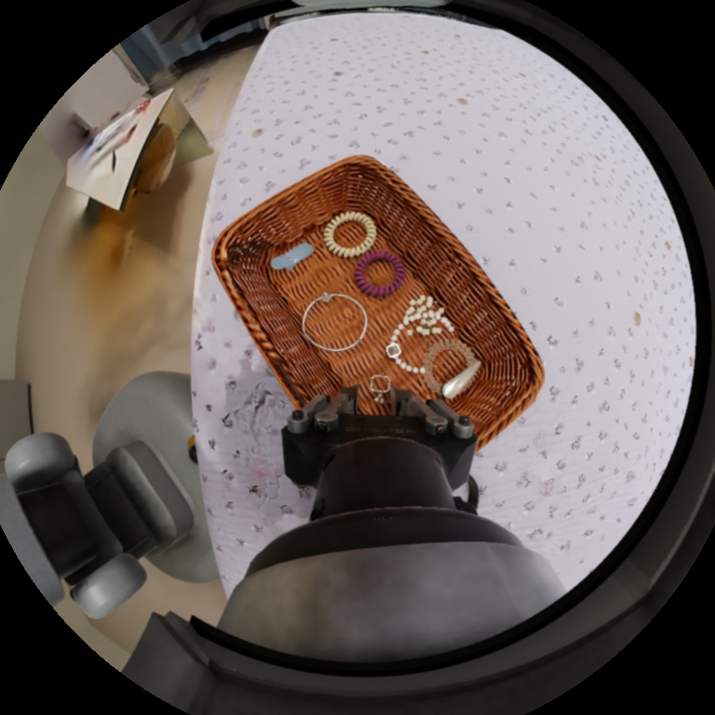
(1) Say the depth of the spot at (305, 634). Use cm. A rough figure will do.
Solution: roughly 2 centimetres
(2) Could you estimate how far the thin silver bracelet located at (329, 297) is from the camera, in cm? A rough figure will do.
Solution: roughly 26 centimetres
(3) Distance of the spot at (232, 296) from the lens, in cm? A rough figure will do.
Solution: roughly 21 centimetres
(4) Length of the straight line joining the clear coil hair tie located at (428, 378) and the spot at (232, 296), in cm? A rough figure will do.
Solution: roughly 19 centimetres
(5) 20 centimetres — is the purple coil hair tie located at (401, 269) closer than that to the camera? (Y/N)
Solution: N
